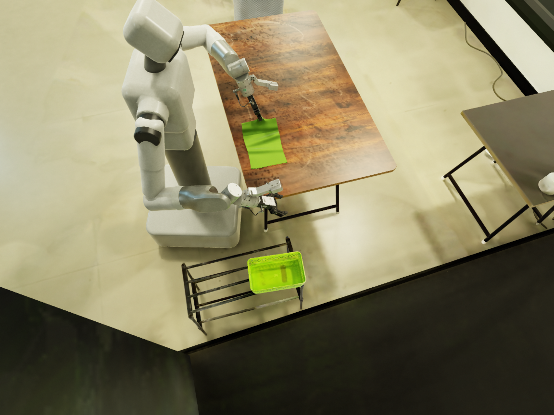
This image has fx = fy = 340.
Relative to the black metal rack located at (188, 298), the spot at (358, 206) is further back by seventy centimetres.
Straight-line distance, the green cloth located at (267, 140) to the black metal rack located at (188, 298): eighty-five centimetres.
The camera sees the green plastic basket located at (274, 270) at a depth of one hundred seventy-two centimetres.
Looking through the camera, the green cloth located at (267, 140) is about one hundred sixty-seven centimetres away.
